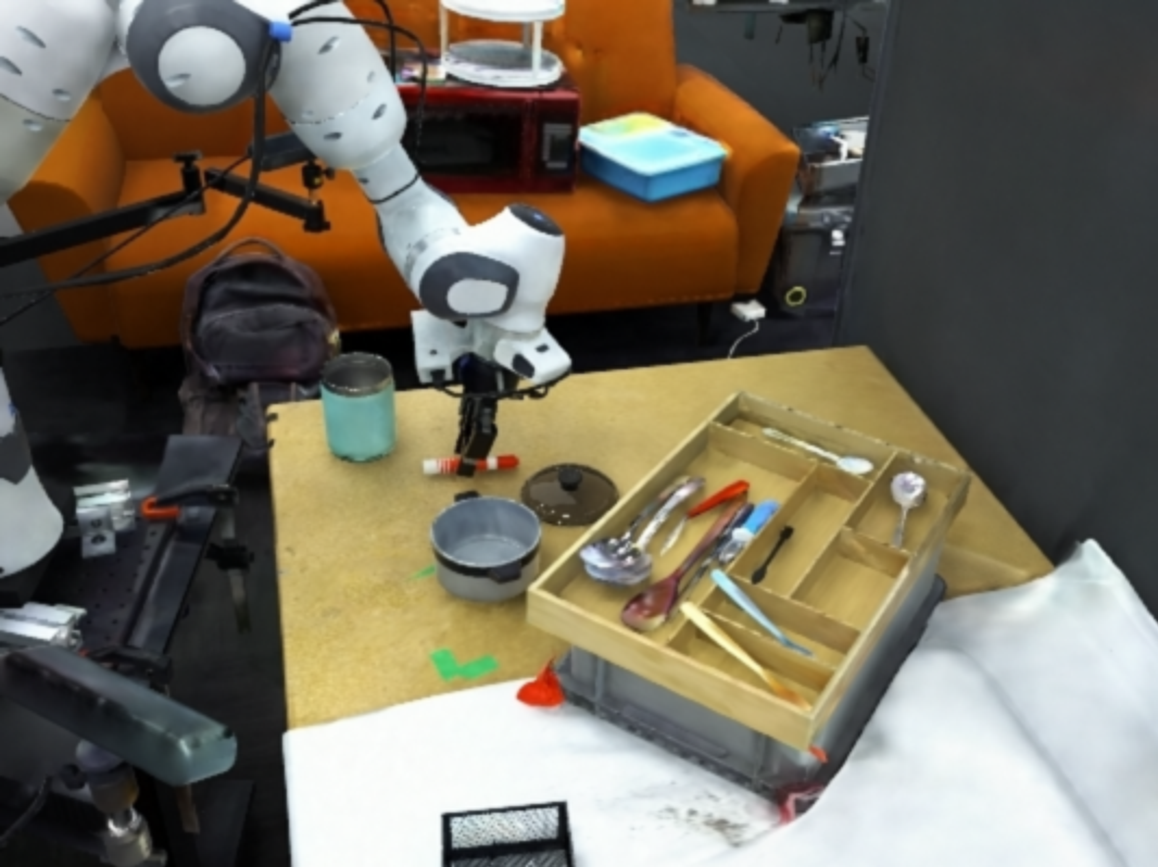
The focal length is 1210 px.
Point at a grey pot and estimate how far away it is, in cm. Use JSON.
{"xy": [492, 550], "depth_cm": 143.1}
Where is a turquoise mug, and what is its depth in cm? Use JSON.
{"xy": [361, 396], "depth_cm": 150.3}
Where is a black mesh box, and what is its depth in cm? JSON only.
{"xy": [450, 861], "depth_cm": 107.7}
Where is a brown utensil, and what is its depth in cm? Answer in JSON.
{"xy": [655, 596], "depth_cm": 120.5}
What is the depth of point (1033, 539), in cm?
158.5
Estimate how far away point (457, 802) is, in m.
1.136
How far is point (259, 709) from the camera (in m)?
2.142
